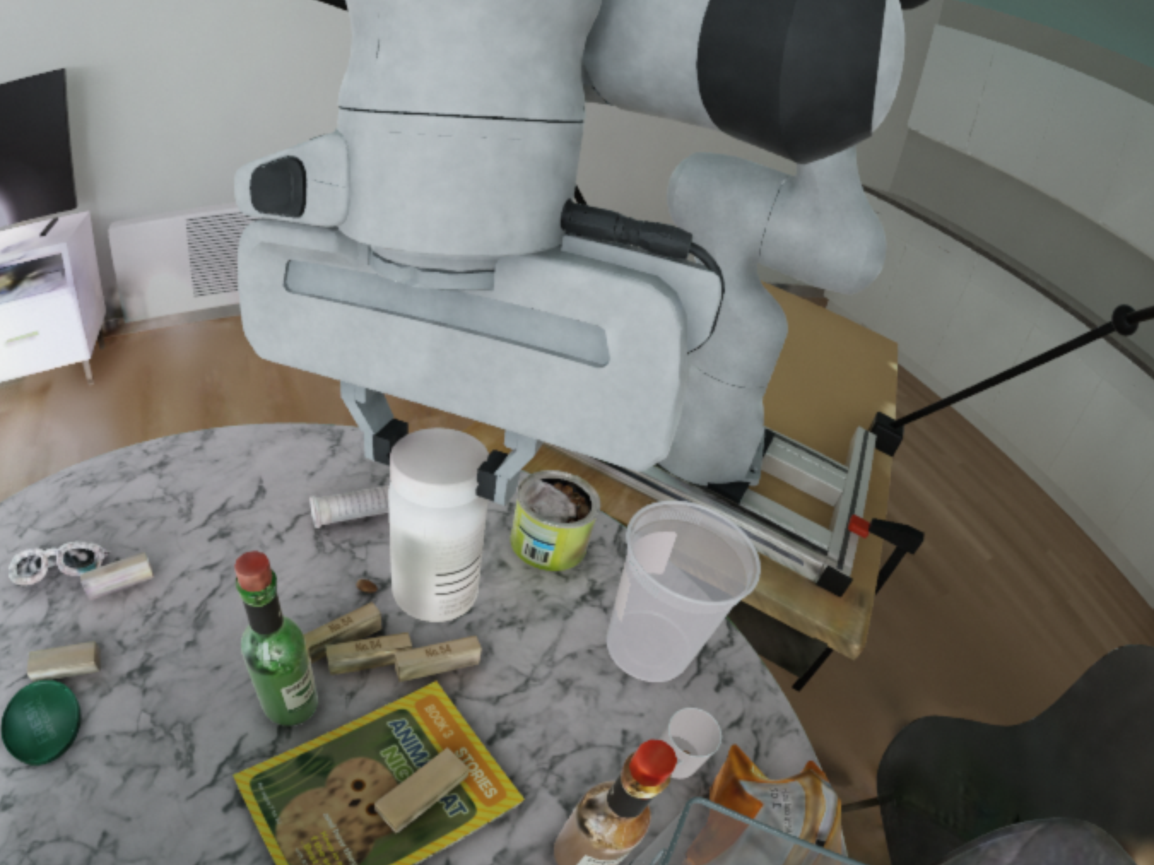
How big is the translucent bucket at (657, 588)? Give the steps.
True span ≈ 16.2 cm
Edges: (608, 652), (724, 516)
Span in the image = √((724 − 608)² + (652 − 516)²) = 179 px
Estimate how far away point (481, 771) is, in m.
0.463
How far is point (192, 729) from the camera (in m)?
0.456
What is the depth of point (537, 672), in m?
0.551
